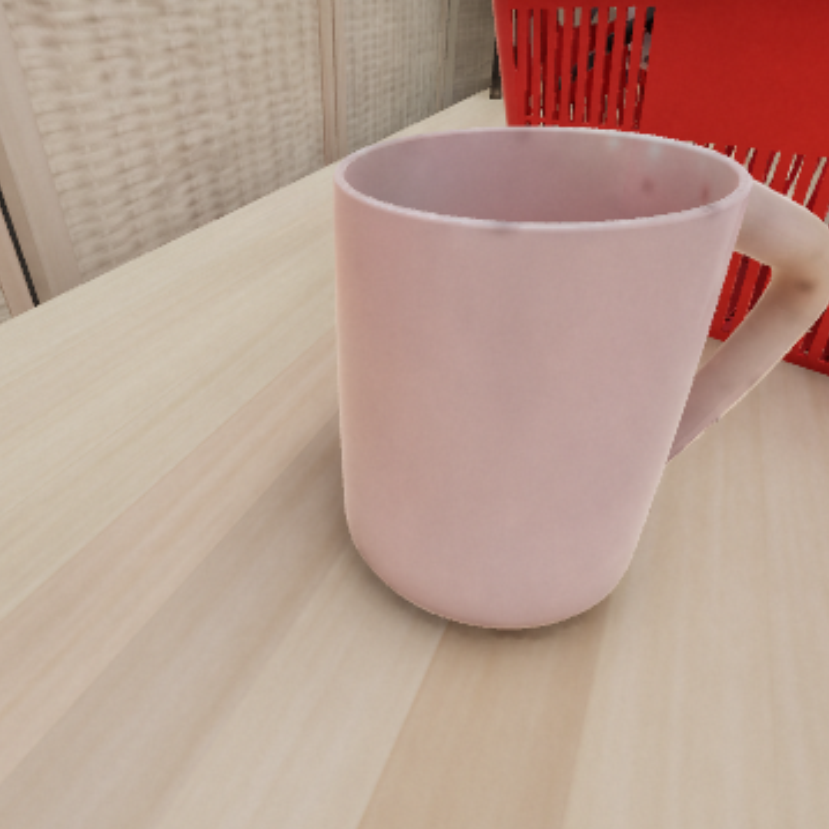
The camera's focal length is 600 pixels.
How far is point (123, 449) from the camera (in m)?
0.217
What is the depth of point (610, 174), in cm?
14.6
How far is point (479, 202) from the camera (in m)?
0.163
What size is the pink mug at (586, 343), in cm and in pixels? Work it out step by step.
Actual size ≈ 11.6 cm
Endpoints: (586, 127), (586, 609)
Size in the image = 609 - 127 = 482 px
